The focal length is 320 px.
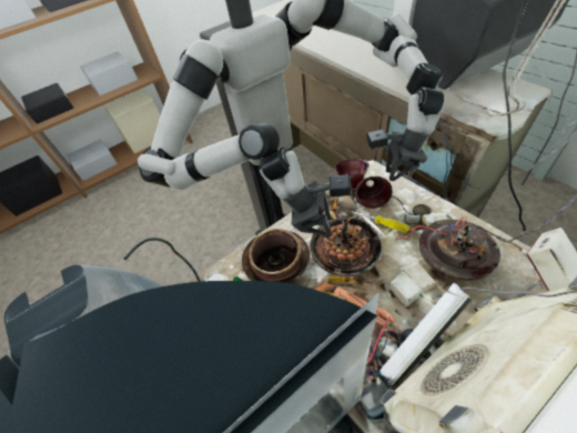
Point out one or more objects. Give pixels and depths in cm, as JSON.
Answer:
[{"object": "brown wooden panel", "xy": [337, 124], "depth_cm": 151.8}, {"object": "copper wound stator", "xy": [342, 241], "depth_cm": 89.0}, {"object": "cream flat appliance", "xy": [503, 389], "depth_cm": 43.8}, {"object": "maroon fan motor", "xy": [448, 254], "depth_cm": 81.8}, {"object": "brown motor housing", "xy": [265, 250], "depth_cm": 97.6}]

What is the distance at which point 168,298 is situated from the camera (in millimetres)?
345

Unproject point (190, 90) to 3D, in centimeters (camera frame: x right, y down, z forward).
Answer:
(-22.0, -28.0, 72.1)

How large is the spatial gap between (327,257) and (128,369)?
0.65m

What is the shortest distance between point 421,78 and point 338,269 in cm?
49.6

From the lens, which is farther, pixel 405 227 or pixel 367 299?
pixel 405 227

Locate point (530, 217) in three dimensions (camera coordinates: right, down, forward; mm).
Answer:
(1380, 6, 1869)

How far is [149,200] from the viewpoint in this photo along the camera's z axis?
2389 mm

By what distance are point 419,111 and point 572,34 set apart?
1493 mm

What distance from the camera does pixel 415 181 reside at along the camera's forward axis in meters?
1.27

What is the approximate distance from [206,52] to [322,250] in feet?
1.85

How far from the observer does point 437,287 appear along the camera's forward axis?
83.7 centimetres

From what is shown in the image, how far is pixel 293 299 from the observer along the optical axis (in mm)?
326

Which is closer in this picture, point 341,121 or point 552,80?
point 341,121

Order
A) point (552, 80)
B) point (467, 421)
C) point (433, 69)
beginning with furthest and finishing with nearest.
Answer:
point (552, 80), point (433, 69), point (467, 421)

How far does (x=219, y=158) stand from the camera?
0.65m

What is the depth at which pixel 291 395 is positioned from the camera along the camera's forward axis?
0.27 m

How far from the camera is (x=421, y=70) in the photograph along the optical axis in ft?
2.44
